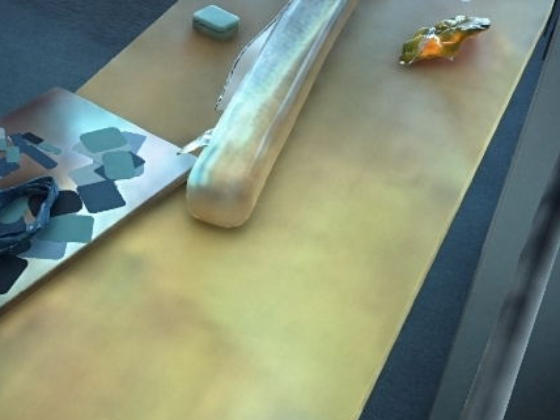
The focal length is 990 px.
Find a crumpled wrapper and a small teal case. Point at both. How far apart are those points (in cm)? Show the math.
Crumpled wrapper: pixel (454, 35), depth ≈ 127.9 cm
Small teal case: pixel (202, 22), depth ≈ 129.8 cm
Gap in the image plane ≈ 32.7 cm
Depth gap = 129.8 − 127.9 = 1.9 cm
Distance = √(gap in the image plane² + depth gap²) = √(32.7² + 1.9²) = 32.8 cm
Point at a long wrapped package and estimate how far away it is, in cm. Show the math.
Position in the image: (285, 59)
Edges: (226, 83), (295, 118)
Apparent span = √((295 − 226)² + (118 − 83)²) = 77 px
Real span ≈ 9.1 cm
Distance = focal length × real span ÷ apparent span = 990 × 9.1 ÷ 77 = 117.0 cm
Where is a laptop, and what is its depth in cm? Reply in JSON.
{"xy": [104, 189], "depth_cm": 102.5}
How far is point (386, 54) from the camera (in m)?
1.29
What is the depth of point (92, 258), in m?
0.97
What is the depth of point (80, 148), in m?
1.08
